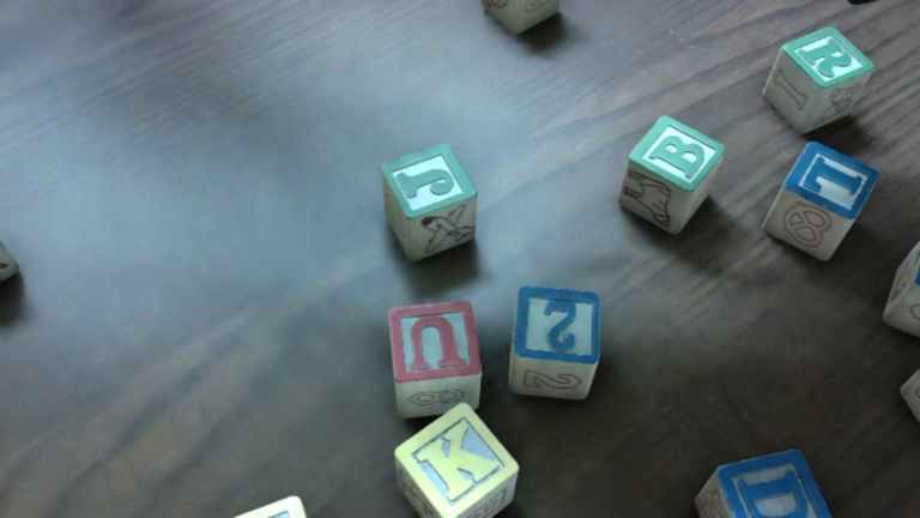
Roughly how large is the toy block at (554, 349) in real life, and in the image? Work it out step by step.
Physical size ≈ 4.1 cm
Edges: (550, 396), (560, 288)
Size in pixels = sqrt((560 - 550)^2 + (396 - 288)^2) = 108 px
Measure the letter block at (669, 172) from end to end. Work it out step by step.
Physical size ≈ 4.1 cm
Edges: (645, 218), (692, 129)
Size in pixels = sqrt((692 - 645)^2 + (218 - 129)^2) = 101 px
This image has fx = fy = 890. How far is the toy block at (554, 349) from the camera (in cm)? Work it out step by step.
Depth = focal length * physical size / size in pixels = 890 * 4.1 / 108 = 33.8 cm
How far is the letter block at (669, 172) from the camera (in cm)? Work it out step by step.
Depth = focal length * physical size / size in pixels = 890 * 4.1 / 101 = 36.1 cm
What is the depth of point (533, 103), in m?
0.417
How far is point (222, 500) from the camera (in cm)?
31.0
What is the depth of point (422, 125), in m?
0.409
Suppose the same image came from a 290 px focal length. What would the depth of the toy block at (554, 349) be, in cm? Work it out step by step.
Depth = focal length * physical size / size in pixels = 290 * 4.1 / 108 = 11.0 cm
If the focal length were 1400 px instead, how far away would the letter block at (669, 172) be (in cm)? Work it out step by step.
Depth = focal length * physical size / size in pixels = 1400 * 4.1 / 101 = 56.8 cm
